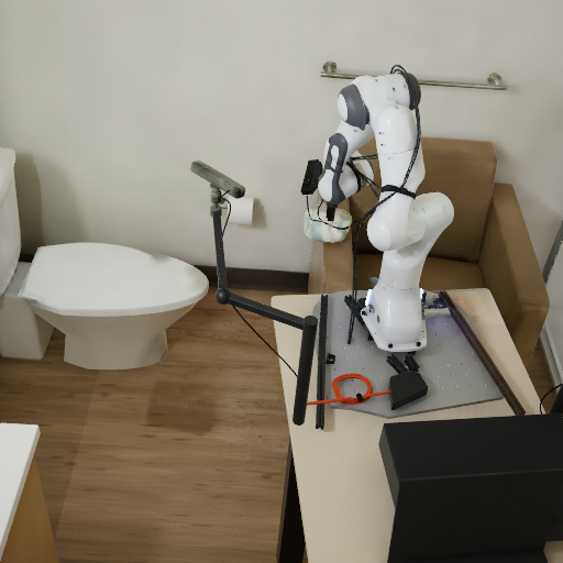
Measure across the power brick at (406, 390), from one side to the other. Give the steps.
Actual size ≈ 8.0 cm
Edges: (400, 374), (411, 401)
Apparent size = √((411 - 400)² + (401 - 374)²) = 29 px
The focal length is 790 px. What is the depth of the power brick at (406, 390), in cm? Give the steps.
Depth = focal length · actual size / apparent size = 790 · 8.0 / 29 = 217.9 cm
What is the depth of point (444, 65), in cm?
287.0
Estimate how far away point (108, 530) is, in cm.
267.7
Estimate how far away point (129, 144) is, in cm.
312.9
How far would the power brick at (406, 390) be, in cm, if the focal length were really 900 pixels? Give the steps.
Depth = focal length · actual size / apparent size = 900 · 8.0 / 29 = 248.3 cm
